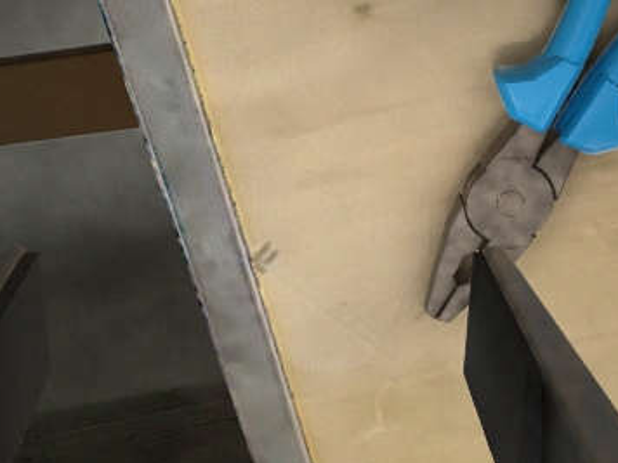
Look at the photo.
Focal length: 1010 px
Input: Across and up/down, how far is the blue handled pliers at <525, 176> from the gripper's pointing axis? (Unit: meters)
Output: Right by 0.090m, down by 0.015m.
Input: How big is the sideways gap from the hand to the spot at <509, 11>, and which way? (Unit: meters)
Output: Right by 0.082m.
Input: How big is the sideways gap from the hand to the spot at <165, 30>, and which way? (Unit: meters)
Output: Left by 0.033m.
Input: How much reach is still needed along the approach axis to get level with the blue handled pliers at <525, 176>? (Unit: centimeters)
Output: Approximately 14.2cm.
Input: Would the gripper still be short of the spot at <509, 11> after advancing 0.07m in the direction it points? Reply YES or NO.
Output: YES.
